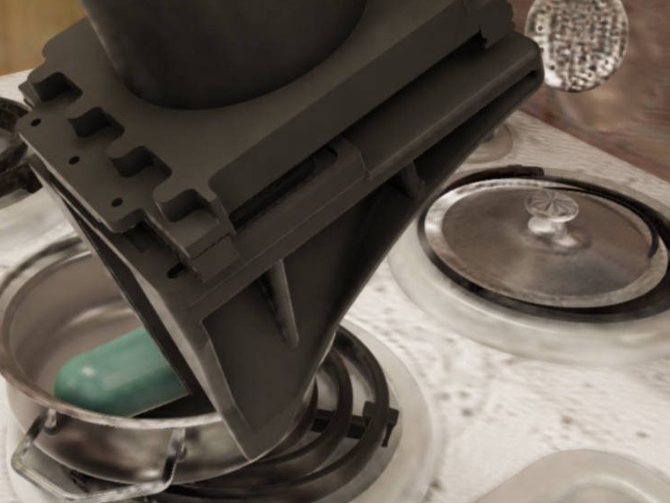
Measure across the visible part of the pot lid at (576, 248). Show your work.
Physical size ~ 9.4 cm
Edge pixels: (425, 218), (667, 267)
Apparent size = sqrt((667 - 425)**2 + (267 - 218)**2) = 247 px
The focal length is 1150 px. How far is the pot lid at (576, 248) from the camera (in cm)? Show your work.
Depth = focal length * physical size / apparent size = 1150 * 9.4 / 247 = 43.8 cm
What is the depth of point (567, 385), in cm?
40.4
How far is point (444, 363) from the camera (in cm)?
40.9
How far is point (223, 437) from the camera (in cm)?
31.2
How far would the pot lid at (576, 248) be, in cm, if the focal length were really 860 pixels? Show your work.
Depth = focal length * physical size / apparent size = 860 * 9.4 / 247 = 32.7 cm
